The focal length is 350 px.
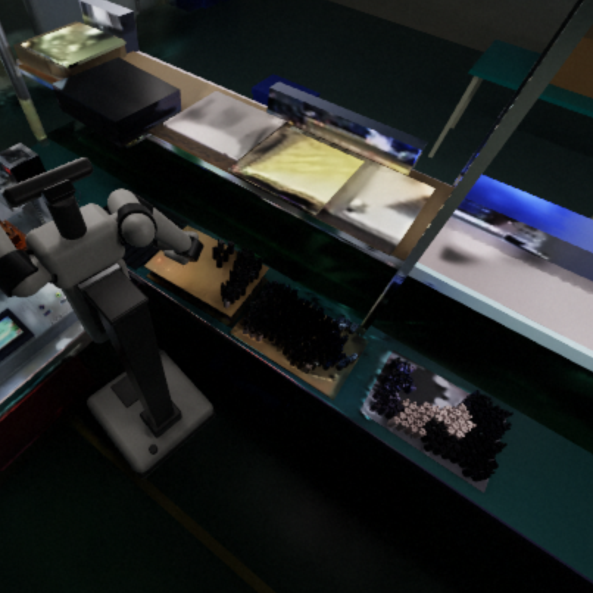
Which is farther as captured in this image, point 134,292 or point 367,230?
point 367,230

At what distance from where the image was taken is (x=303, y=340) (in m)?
1.348

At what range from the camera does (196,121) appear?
1435mm

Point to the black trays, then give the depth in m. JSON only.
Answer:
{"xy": [100, 100], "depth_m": 1.271}

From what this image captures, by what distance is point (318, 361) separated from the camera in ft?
4.266

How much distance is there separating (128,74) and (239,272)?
938mm

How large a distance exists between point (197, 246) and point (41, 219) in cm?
85.8

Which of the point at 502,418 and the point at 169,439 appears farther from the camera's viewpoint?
the point at 169,439

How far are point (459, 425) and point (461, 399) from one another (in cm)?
14.9

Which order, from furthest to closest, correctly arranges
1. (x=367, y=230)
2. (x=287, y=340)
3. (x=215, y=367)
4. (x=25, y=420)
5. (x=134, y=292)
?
(x=215, y=367) → (x=25, y=420) → (x=287, y=340) → (x=367, y=230) → (x=134, y=292)

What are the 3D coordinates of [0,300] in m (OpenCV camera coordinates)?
(-1.152, 0.014, 1.196)

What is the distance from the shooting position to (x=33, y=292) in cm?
70.0

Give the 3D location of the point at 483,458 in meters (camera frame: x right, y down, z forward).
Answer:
(0.579, 0.521, 1.213)

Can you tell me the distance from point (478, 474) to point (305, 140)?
132.7 centimetres

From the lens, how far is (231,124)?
1.464 metres

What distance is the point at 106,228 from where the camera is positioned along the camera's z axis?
2.560 feet

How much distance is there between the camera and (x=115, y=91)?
4.334ft

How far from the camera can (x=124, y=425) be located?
1545 mm
